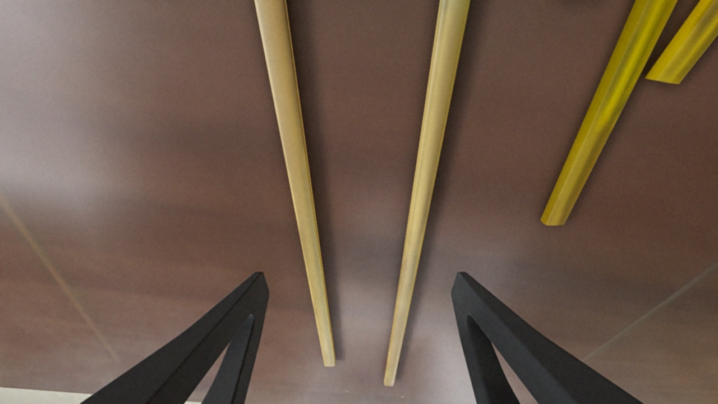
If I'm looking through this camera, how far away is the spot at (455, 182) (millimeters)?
97 millimeters.

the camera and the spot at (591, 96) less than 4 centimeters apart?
No.

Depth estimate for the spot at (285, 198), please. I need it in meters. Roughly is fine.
0.10 meters.

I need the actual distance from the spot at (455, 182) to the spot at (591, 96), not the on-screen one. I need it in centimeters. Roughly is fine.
5 centimeters.

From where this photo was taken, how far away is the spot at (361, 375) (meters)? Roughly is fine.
0.19 meters.

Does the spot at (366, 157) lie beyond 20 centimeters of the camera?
No.

